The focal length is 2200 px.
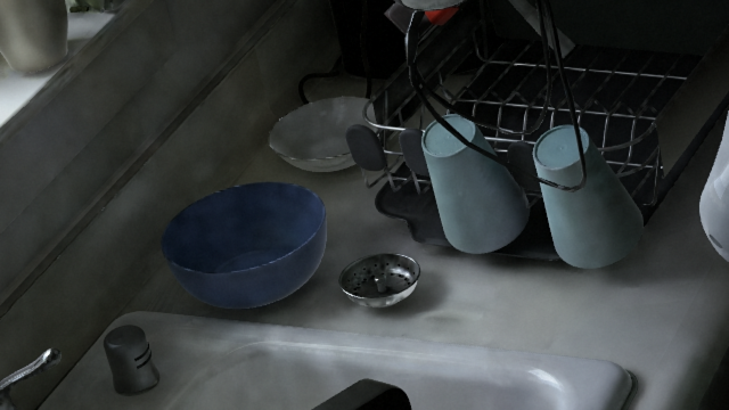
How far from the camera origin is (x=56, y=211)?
86.53 inches

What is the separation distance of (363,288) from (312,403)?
0.131 m

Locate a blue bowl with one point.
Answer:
(243, 267)

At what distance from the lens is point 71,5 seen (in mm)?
2246

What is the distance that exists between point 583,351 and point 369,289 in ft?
0.811

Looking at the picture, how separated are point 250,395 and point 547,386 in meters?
0.317

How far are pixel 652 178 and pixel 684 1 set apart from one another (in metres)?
0.219

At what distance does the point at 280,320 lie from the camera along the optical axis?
85.48 inches

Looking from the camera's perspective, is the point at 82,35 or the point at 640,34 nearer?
the point at 82,35

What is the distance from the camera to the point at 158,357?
84.34 inches

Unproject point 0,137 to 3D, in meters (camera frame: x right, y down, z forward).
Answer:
(-0.340, -0.063, 2.060)

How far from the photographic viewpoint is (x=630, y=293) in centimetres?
209.5

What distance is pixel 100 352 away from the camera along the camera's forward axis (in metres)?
2.156

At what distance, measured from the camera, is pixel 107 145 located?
227.1 cm

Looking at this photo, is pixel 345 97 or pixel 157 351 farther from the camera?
pixel 345 97

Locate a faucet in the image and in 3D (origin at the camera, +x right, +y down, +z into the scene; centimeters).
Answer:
(51,361), at (-26.1, 13.1, 184.0)

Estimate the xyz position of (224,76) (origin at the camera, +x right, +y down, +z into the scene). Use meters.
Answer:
(-0.154, -0.142, 2.434)

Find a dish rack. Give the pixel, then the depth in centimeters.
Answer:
(694, 114), 219.6 centimeters

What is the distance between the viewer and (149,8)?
229.7 centimetres

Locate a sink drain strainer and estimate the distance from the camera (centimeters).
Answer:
(383, 276), 215.7 centimeters

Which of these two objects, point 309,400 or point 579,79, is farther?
point 579,79

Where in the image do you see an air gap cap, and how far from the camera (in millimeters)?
(125, 384), 2090 millimeters
